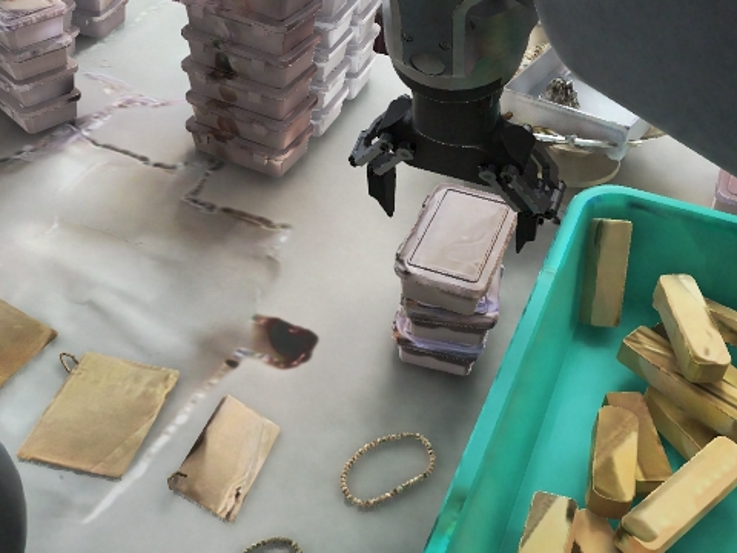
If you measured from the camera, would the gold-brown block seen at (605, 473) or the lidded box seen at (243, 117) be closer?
Closer: the gold-brown block
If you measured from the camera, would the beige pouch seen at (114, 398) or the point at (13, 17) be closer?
Closer: the beige pouch seen at (114, 398)
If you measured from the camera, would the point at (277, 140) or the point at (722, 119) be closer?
Closer: the point at (722, 119)
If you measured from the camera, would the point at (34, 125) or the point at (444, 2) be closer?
Closer: the point at (444, 2)
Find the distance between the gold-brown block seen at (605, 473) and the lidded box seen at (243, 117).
Looks like 45.1 cm.
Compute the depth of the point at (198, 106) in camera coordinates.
Its depth is about 82.5 cm.
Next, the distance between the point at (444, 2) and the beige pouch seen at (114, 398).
Around 40.2 cm, point to point.
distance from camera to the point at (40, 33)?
Depth: 82.8 cm.
